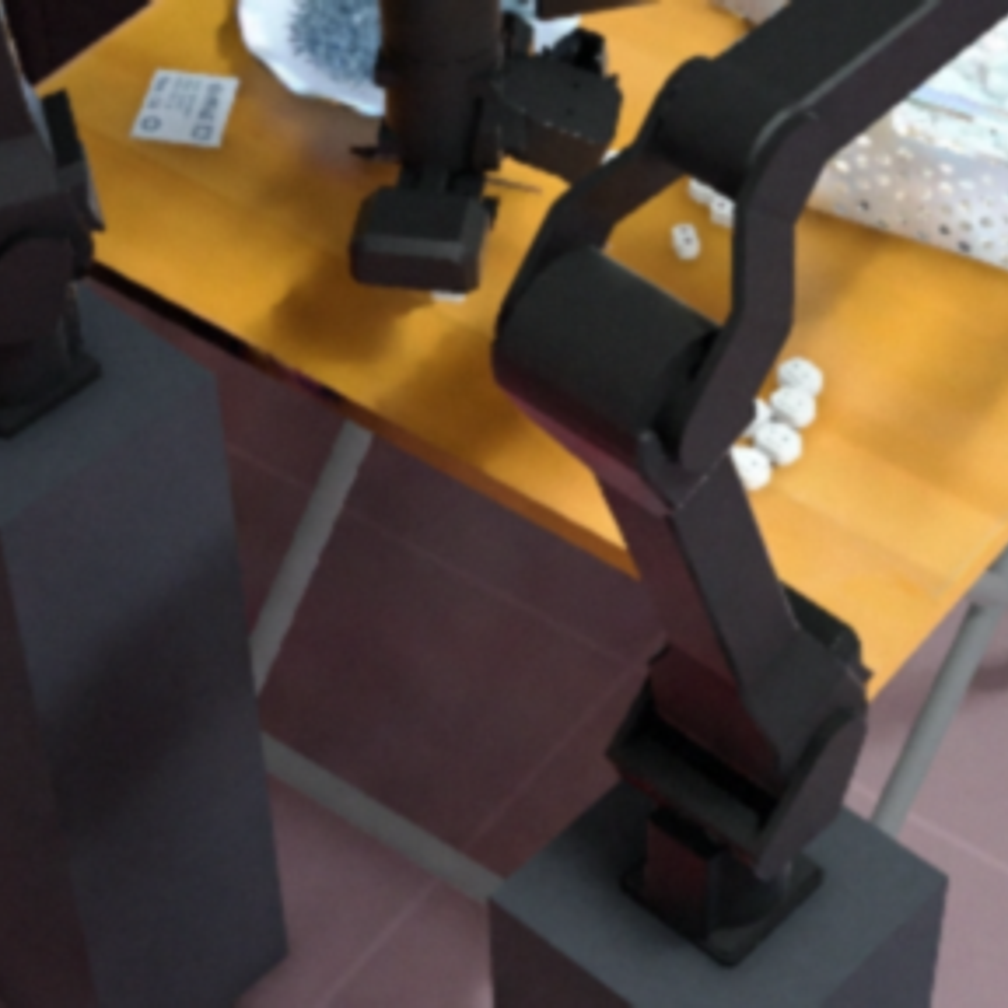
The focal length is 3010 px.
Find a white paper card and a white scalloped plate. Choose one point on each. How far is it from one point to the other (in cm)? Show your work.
White paper card: pixel (187, 110), depth: about 163.5 cm
White scalloped plate: pixel (274, 54), depth: about 164.9 cm
Gap in the image plane: about 5.6 cm
Depth gap = 164.9 - 163.5 = 1.4 cm
Distance = sqrt(gap in the image plane^2 + depth gap^2) = sqrt(5.6^2 + 1.4^2) = 5.8 cm
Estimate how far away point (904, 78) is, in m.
1.005
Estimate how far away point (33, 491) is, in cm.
144.4
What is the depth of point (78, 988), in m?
1.725
